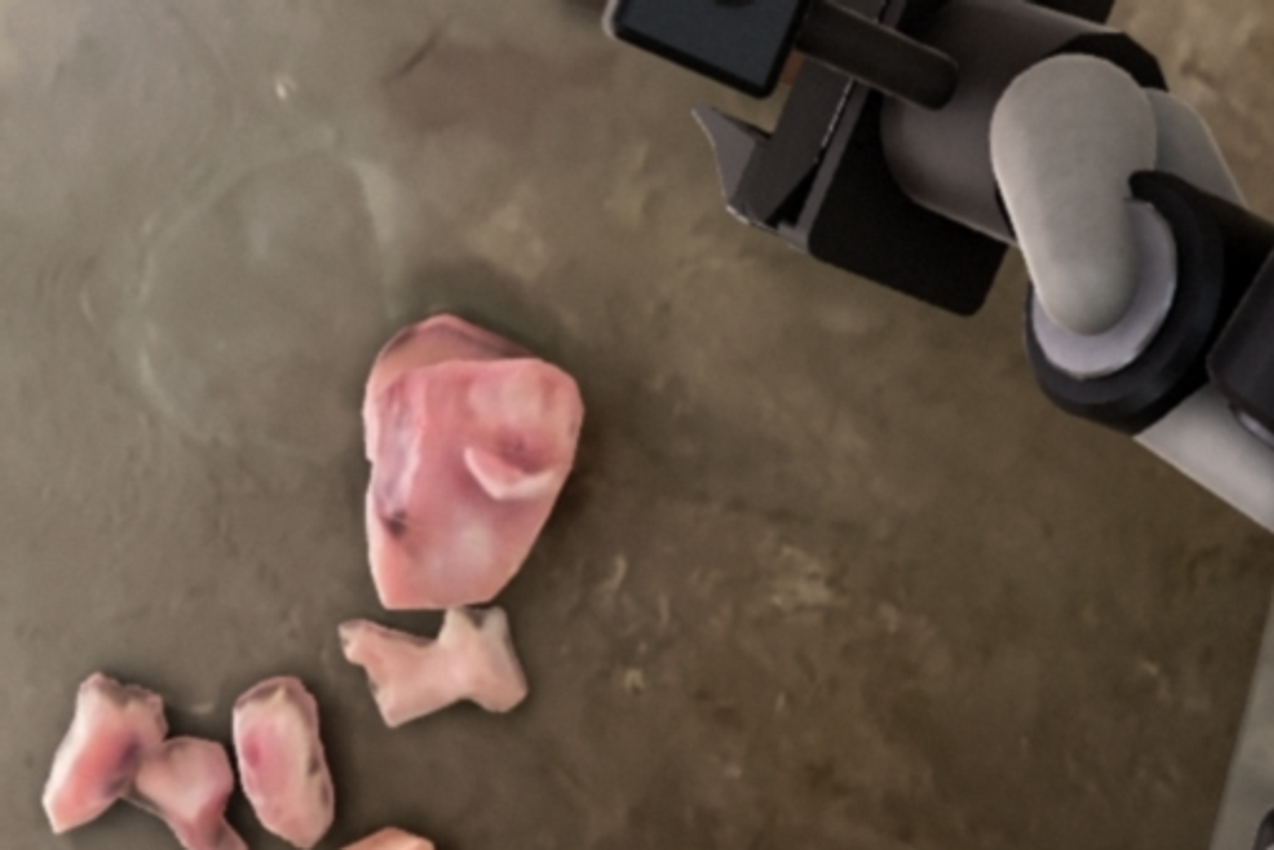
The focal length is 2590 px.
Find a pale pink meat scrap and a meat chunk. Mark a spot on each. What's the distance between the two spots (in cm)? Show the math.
Pale pink meat scrap: pixel (487, 670), depth ≈ 88.9 cm
Meat chunk: pixel (166, 788), depth ≈ 91.5 cm
Gap in the image plane ≈ 12.4 cm
Depth gap = 91.5 - 88.9 = 2.6 cm
Distance = √(gap in the image plane² + depth gap²) = √(12.4² + 2.6²) = 12.7 cm
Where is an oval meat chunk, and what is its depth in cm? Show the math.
Pixel: (269, 740)
Edges: (265, 680), (300, 847)
Apparent size = √((300 - 265)² + (847 - 680)²) = 171 px
Real size ≈ 6.0 cm
Depth = focal length × real size / apparent size = 2590 × 6.0 / 171 = 90.9 cm
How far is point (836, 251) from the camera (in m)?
0.656
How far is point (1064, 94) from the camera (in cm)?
59.8
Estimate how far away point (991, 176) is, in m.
0.618
